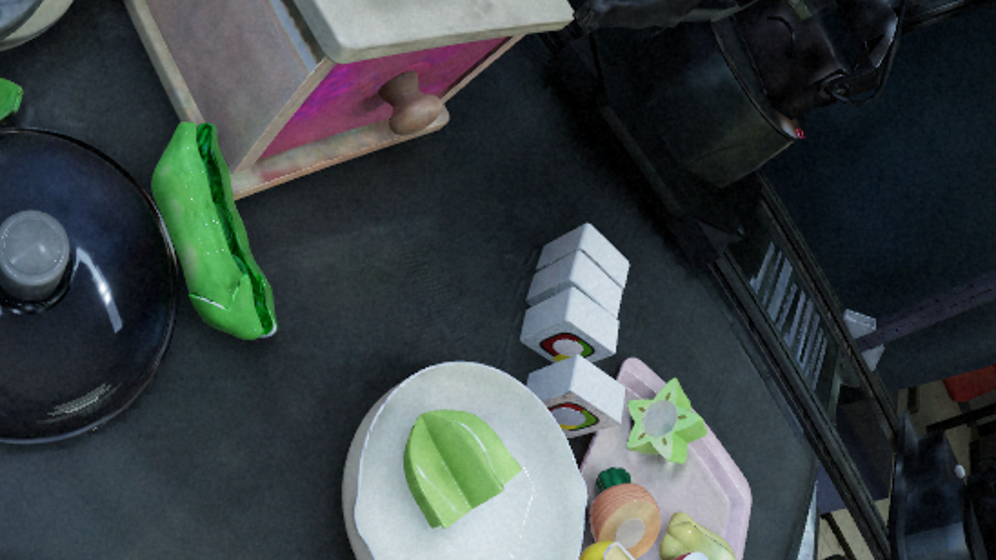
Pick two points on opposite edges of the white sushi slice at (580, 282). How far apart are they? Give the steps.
True size ≈ 4.7 cm
Endpoints: (534, 276), (619, 287)
Apparent size = √((619 - 534)² + (287 - 276)²) = 86 px
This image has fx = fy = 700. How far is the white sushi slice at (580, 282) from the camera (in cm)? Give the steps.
Distance from the camera = focal length · true size / apparent size = 700 · 4.7 / 86 = 38.3 cm
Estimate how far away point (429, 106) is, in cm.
28.4
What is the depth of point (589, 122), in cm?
49.8
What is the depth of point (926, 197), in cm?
59.6
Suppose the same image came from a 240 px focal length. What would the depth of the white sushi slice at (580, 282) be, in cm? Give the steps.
Distance from the camera = focal length · true size / apparent size = 240 · 4.7 / 86 = 13.1 cm
